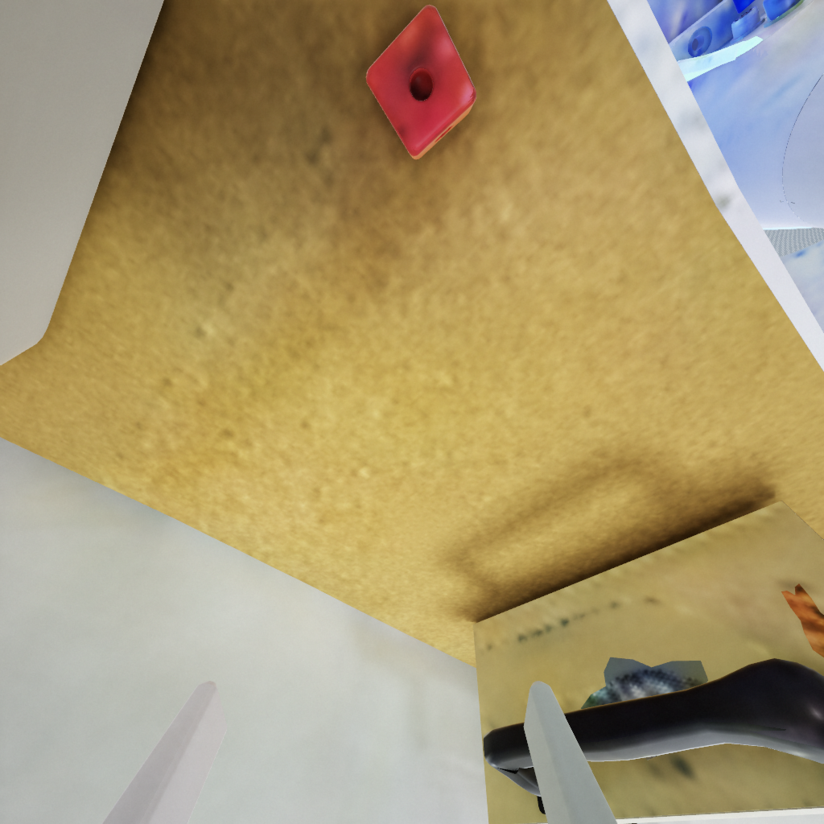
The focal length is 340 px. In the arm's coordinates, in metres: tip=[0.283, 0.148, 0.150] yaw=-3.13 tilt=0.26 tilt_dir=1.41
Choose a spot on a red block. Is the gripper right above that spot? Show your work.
Red block: at (430, 84)
Where the gripper would land: (410, 377)
Offset right in the picture ~ 0.010 m
Offset up in the picture ~ 0.148 m
Picture right, in the arm's axes = (cos(yaw), sin(yaw)) = (cos(-3.13), sin(-3.13)) = (-1.000, -0.012)
Picture up, in the arm's axes = (-sin(yaw), cos(yaw)) = (0.012, -1.000)
Move = offset right * picture right + offset up * picture up = 0.010 * (-1.000, -0.012) + 0.148 * (0.012, -1.000) = (-0.008, -0.148) m
Goal = tip + move = (0.283, 0.148) + (-0.008, -0.148) = (0.275, 0.000) m
Length of the move = sqrt((-0.008)**2 + (-0.148)**2) = 0.148 m
Lined up (within 0.02 m)? 0.148 >= 0.02, so no
